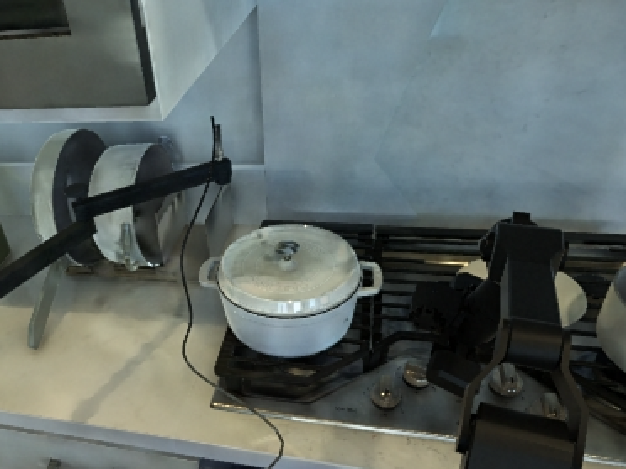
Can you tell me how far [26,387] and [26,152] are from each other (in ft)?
2.25

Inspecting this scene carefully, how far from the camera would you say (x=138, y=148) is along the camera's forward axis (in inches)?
41.23

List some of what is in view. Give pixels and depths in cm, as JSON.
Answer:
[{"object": "hob grate", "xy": [226, 348], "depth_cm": 88.8}]

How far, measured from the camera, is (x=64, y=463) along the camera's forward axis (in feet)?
2.96

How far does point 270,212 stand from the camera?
1.29 m

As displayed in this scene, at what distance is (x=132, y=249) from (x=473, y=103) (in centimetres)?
71.0

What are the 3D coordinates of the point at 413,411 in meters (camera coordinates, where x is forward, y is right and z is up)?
(0.843, 0.142, -0.272)

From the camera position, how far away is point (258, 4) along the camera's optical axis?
1043 millimetres

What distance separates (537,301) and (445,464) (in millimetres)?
370

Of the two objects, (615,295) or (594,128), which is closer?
(615,295)

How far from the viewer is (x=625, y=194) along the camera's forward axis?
1.20 m

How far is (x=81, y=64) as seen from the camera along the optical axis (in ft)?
1.69

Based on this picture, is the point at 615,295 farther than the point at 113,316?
No

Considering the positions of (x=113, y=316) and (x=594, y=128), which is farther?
(x=594, y=128)

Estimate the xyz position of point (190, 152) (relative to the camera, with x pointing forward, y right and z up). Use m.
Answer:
(1.244, -0.296, 0.192)

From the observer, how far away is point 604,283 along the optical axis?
106.1cm

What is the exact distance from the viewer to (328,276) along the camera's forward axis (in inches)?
34.11

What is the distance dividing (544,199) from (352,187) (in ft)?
1.23
